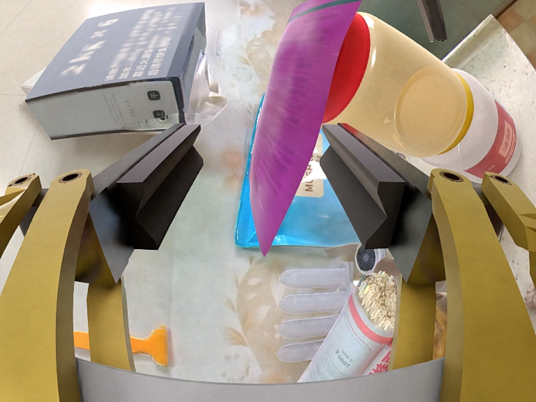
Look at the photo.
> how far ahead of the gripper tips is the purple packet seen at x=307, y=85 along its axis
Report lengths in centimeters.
6.5 cm more.
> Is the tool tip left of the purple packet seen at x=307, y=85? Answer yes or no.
Yes.
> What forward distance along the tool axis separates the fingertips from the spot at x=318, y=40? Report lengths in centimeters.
About 6.8 cm.
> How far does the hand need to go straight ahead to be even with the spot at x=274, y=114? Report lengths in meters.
Something like 0.117 m.
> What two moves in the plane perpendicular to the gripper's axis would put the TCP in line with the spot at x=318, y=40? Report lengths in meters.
Move 0.039 m right and 0.057 m up.
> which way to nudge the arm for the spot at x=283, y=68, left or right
Confirmed: right.
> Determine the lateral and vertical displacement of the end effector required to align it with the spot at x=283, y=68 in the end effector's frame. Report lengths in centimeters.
Shift 1.9 cm right and 3.6 cm up.
